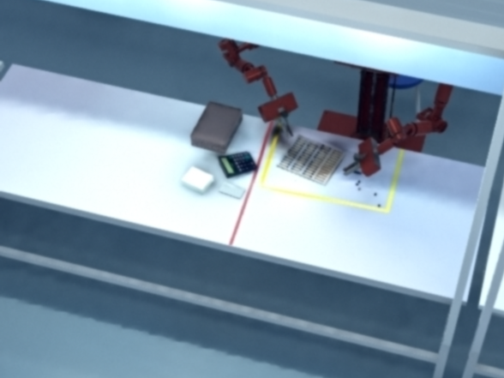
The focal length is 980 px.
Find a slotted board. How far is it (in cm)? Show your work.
Pixel: (288, 162)
Opposite edges: (287, 150), (335, 169)
Span in the image = √((335 − 287)² + (169 − 150)²) = 52 px
Actual span ≈ 24.3 cm
Distance = focal length × actual span / span in the image = 980 × 24.3 / 52 = 458.0 cm
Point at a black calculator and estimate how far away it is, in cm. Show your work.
Pixel: (233, 164)
Opposite edges: (221, 168), (252, 158)
Span in the image = √((252 − 221)² + (168 − 158)²) = 33 px
Actual span ≈ 15.1 cm
Distance = focal length × actual span / span in the image = 980 × 15.1 / 33 = 448.4 cm
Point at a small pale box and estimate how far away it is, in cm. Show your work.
Pixel: (199, 179)
Opposite edges: (185, 174), (209, 186)
Span in the image = √((209 − 185)² + (186 − 174)²) = 27 px
Actual span ≈ 11.9 cm
Distance = focal length × actual span / span in the image = 980 × 11.9 / 27 = 431.9 cm
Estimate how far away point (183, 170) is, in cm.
433.3
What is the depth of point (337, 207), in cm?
423.0
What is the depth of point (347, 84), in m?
5.751
